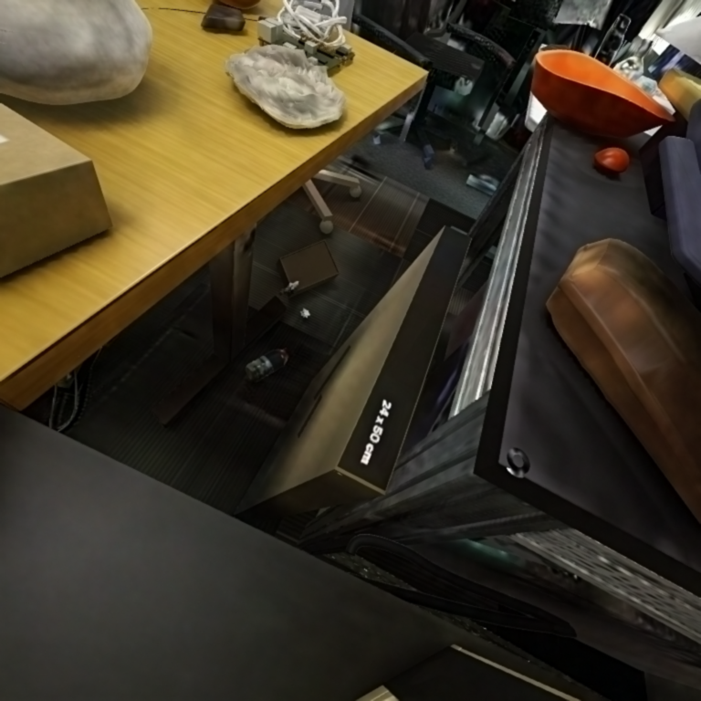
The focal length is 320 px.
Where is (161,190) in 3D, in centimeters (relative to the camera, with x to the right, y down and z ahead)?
(-15.0, -12.7, 25.7)

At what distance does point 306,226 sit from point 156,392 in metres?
0.919

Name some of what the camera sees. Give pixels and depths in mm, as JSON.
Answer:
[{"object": "small black block", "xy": [235, 22], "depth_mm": 454}, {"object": "white cable coil", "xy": [318, 24], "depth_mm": 510}, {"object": "orange dish", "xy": [603, 109], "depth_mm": 361}, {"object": "long carton", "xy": [366, 427], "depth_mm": 299}]

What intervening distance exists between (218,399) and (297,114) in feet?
2.607

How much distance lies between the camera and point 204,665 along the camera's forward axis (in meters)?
0.142

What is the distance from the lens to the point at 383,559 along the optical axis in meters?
0.841

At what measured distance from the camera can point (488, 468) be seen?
0.458 ft

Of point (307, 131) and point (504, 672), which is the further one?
point (307, 131)

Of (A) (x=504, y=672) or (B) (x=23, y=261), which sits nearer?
(A) (x=504, y=672)

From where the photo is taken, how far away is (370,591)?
0.172m

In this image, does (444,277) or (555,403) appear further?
(444,277)

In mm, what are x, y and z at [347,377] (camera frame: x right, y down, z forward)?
(-5, 41, 493)

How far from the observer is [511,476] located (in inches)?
5.36

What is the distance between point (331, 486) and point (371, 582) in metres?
0.116

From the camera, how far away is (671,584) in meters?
0.146

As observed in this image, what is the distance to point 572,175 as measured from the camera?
1.064ft

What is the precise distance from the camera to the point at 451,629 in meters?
0.171

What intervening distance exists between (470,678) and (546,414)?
0.374 ft
